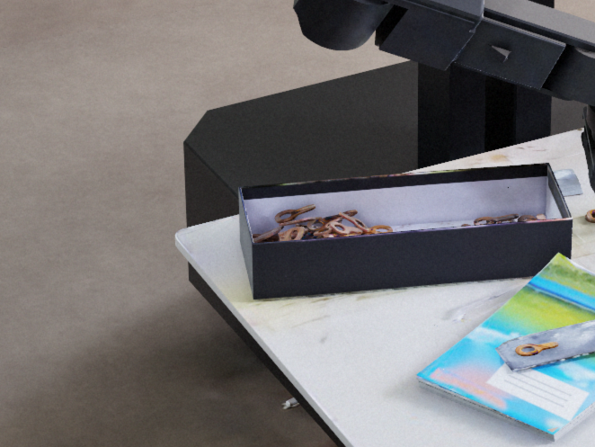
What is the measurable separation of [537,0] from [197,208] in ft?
1.753

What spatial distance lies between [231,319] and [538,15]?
880 millimetres

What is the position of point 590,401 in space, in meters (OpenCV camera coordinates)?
(0.287, 0.174, 2.927)

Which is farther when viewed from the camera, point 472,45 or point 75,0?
point 75,0

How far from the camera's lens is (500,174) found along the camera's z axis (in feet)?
10.581

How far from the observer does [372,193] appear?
3218 mm

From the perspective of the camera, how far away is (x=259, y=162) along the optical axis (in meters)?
3.764

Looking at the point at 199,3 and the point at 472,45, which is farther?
the point at 199,3

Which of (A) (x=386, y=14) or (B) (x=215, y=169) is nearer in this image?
(A) (x=386, y=14)

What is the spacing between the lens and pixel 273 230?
3.199 meters

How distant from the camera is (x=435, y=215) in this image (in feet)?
10.634

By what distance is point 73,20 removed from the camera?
4685 mm

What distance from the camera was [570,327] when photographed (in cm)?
303.0

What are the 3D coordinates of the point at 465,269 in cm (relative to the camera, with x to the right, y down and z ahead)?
(17.6, 4.8, 313.8)

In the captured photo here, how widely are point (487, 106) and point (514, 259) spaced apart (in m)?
0.628

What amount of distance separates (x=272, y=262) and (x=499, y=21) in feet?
1.123

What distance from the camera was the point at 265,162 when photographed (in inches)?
148.19
